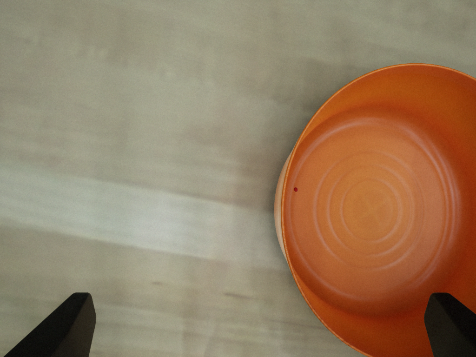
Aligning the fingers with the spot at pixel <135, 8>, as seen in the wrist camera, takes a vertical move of five centimetres up.
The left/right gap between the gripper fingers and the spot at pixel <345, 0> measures five centimetres to the right.
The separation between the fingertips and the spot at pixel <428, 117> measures fourteen centimetres.
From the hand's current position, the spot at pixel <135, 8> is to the left.
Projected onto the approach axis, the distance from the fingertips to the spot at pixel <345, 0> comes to fifteen centimetres.
